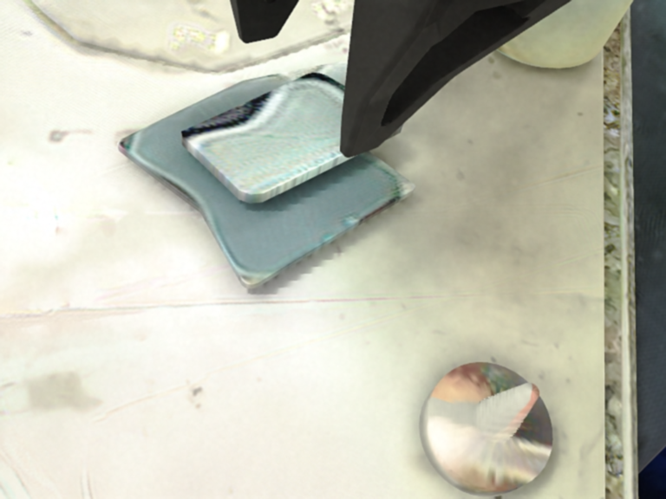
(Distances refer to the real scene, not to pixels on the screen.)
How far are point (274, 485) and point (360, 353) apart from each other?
0.048m

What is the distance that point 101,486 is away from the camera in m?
0.180

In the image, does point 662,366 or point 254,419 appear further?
point 662,366

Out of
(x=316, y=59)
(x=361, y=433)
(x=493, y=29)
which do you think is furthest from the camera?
(x=316, y=59)

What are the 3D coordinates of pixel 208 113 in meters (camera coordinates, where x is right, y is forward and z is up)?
(-0.044, 0.241, 0.049)

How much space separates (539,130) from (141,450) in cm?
19.3

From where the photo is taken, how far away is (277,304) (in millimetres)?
216

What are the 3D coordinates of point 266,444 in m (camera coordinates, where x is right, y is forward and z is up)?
(-0.019, 0.193, -0.055)

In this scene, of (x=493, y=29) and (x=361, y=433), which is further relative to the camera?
(x=361, y=433)

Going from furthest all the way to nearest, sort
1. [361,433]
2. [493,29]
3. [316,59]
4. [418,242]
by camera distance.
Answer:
[316,59]
[418,242]
[361,433]
[493,29]

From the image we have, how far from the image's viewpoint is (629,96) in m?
0.298

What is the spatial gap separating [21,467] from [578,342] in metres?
0.173

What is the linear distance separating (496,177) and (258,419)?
12.9cm

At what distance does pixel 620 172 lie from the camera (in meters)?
0.274

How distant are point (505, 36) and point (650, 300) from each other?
142 millimetres

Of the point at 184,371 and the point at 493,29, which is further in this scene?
the point at 184,371

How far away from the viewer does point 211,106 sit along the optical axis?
24.3 centimetres

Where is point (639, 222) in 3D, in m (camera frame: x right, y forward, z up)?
(0.129, 0.287, 0.012)

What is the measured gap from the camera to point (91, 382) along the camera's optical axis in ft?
0.636

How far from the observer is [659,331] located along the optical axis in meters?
0.261

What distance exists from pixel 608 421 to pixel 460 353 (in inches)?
2.06

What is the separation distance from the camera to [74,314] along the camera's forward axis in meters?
0.204

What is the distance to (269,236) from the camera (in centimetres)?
22.0
